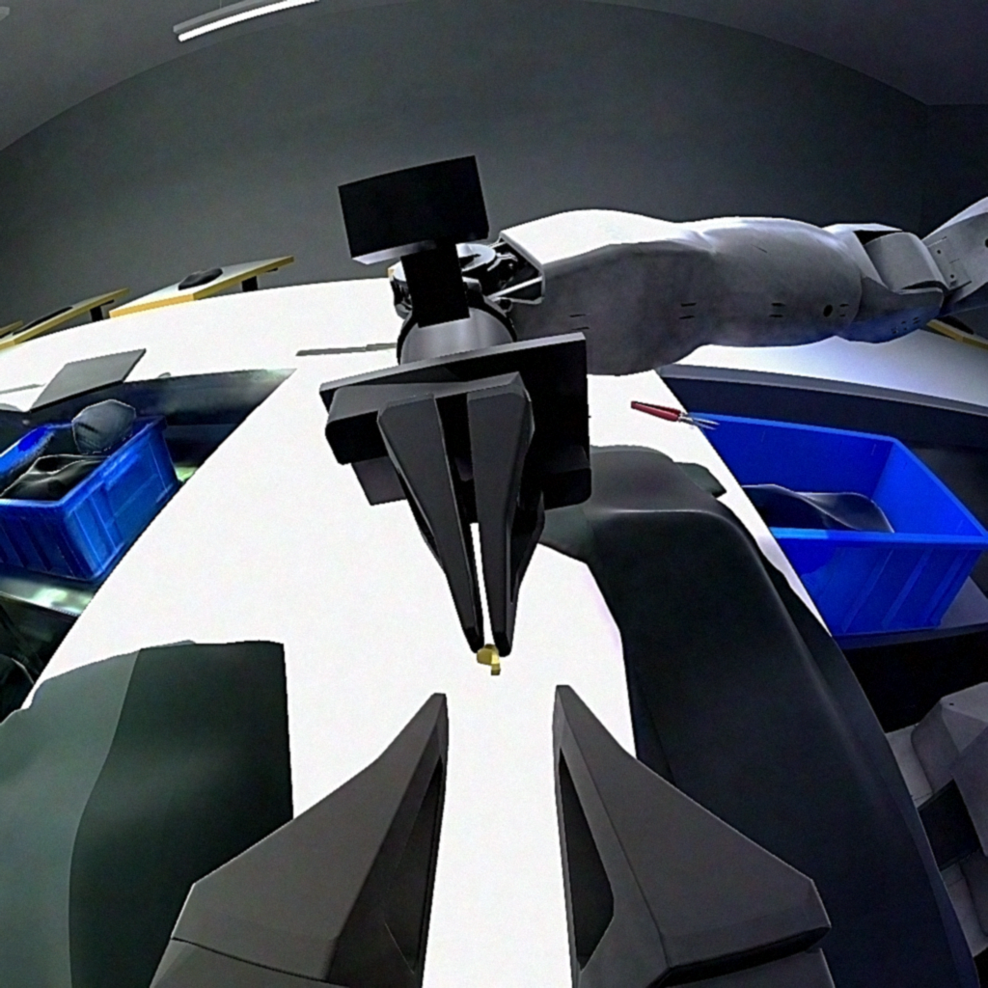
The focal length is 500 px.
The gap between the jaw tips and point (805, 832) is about 17.6 cm.
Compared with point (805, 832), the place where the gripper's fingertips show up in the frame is higher.
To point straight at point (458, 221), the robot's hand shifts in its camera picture up.
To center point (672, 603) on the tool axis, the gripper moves 10.3 cm to the right and 7.6 cm down.
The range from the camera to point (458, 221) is 13.0 cm.
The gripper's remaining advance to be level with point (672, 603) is 15.8 cm.
